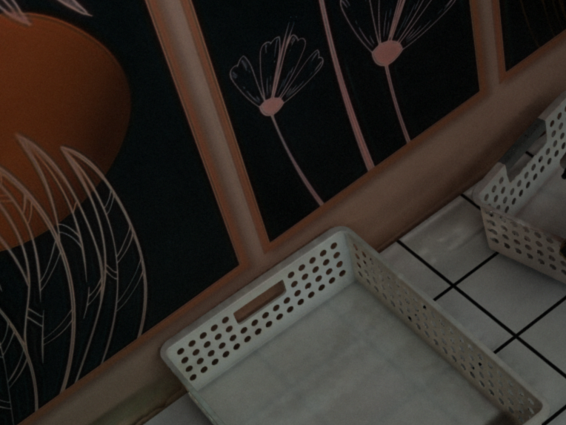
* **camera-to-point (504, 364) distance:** 1.2 metres
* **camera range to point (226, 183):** 1.2 metres
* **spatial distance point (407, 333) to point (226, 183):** 0.3 metres
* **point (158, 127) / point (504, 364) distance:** 0.4 metres
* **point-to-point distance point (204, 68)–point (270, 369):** 0.4 metres
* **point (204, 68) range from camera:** 1.1 metres
